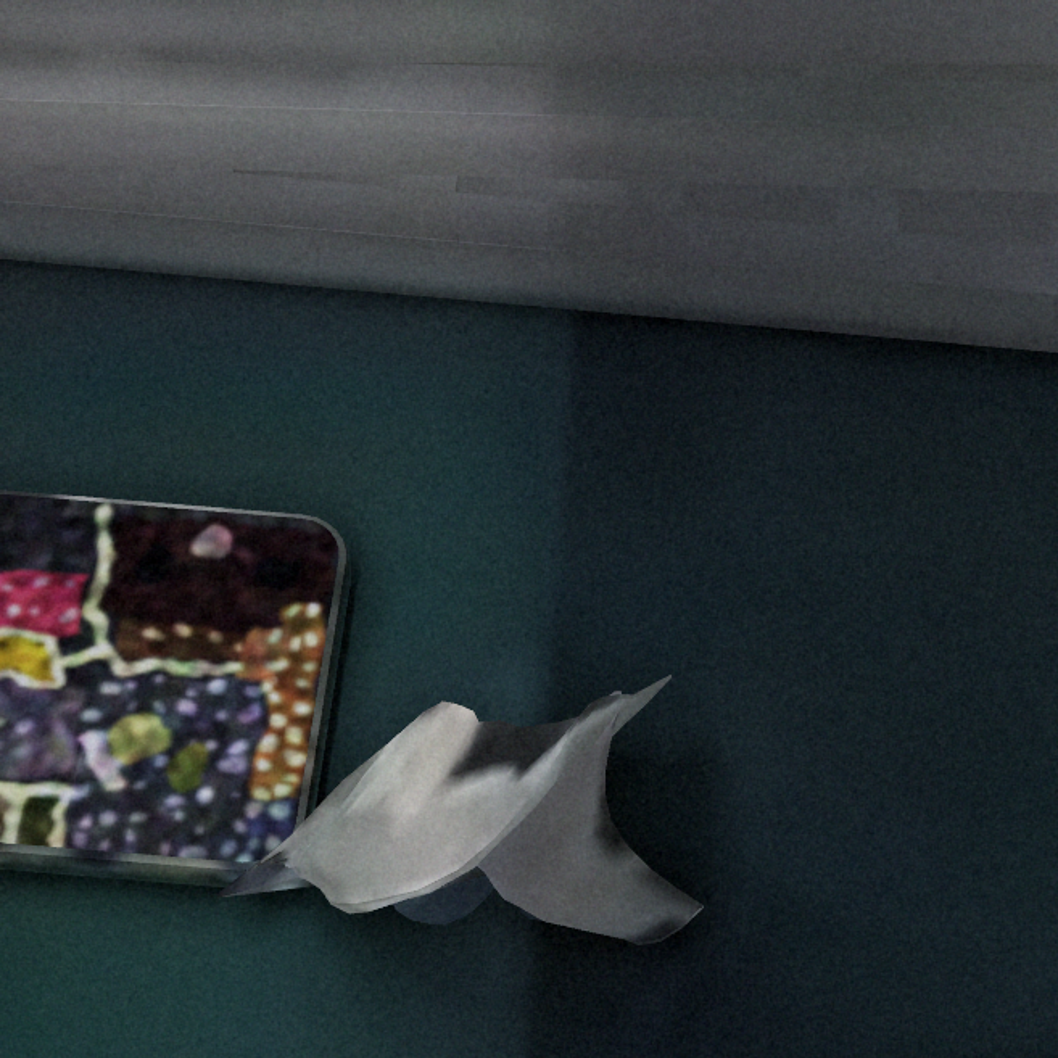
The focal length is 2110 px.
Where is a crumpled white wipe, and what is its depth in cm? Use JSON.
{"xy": [440, 805], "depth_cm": 36.7}
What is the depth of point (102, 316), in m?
0.472
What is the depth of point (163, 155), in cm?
46.4
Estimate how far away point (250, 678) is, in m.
0.415
